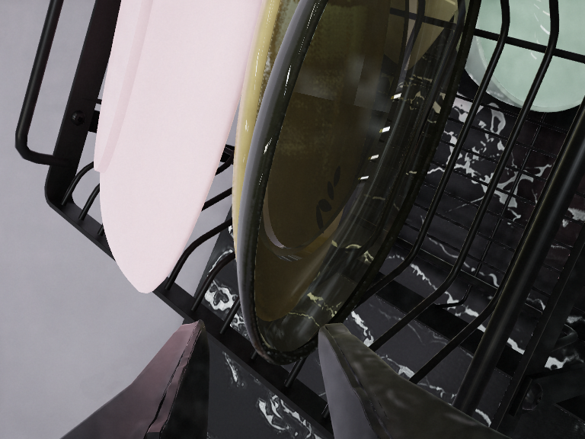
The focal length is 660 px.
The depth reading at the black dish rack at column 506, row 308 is 16.0 centimeters.
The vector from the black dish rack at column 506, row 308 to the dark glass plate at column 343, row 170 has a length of 8.1 centimeters.
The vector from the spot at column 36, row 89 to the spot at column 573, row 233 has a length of 33.3 centimeters.
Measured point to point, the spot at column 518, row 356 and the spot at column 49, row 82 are 36.8 centimeters apart.
